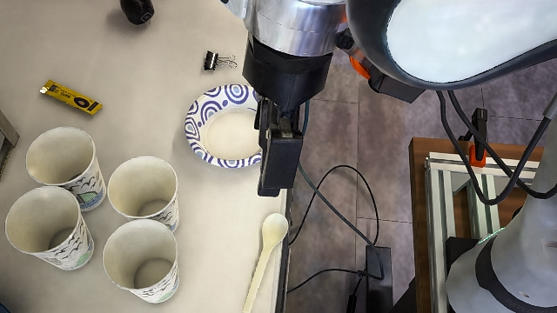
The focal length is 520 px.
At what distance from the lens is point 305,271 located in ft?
5.285

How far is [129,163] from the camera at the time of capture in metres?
0.681

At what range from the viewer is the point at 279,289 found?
2.537 ft

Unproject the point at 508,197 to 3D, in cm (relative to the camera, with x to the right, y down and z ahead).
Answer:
(41.1, 7.4, 93.8)

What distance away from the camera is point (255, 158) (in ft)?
2.540

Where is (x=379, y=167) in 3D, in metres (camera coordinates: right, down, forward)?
(0.348, 0.037, 1.800)

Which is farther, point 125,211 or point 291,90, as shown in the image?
point 125,211

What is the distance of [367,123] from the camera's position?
189.0cm

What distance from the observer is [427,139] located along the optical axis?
3.270ft

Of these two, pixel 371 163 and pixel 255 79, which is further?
pixel 371 163

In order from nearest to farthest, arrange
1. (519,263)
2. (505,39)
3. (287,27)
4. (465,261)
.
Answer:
1. (505,39)
2. (287,27)
3. (519,263)
4. (465,261)

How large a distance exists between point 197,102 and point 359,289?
982 millimetres

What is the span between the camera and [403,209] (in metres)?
1.725

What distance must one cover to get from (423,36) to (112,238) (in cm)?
48.4

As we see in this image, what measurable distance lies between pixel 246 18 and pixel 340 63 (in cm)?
166.1

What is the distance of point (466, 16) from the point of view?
9.91 inches

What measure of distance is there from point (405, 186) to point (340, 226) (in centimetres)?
27.0
